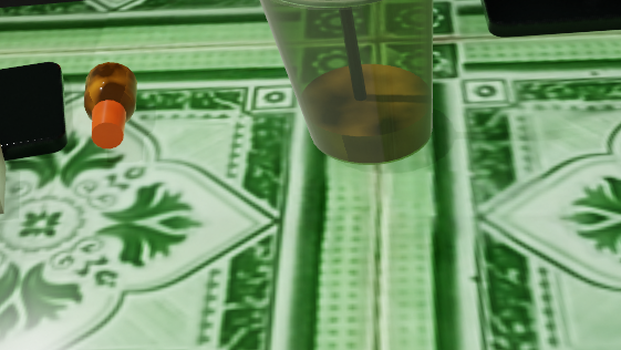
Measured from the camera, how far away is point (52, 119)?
2.847 feet

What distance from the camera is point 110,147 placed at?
842mm

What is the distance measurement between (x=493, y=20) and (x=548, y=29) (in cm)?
4.1

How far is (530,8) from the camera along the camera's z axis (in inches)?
37.38

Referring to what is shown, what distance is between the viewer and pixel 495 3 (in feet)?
3.144

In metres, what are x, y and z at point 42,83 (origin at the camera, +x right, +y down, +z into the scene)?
(-0.196, -0.067, 0.906)

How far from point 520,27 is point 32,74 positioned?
14.30 inches

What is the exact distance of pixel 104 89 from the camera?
2.799ft

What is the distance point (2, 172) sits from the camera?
32.52 inches

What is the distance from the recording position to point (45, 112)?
875 millimetres

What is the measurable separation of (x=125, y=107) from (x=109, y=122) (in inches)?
1.16

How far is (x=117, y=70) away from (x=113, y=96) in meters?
0.028

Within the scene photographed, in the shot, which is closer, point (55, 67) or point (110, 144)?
point (110, 144)

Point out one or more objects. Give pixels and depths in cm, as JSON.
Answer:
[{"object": "small orange-capped brown bottle", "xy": [110, 79], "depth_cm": 86.0}]

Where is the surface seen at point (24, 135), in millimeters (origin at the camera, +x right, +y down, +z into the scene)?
(-197, -27, 853)

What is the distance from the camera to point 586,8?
94.4 cm
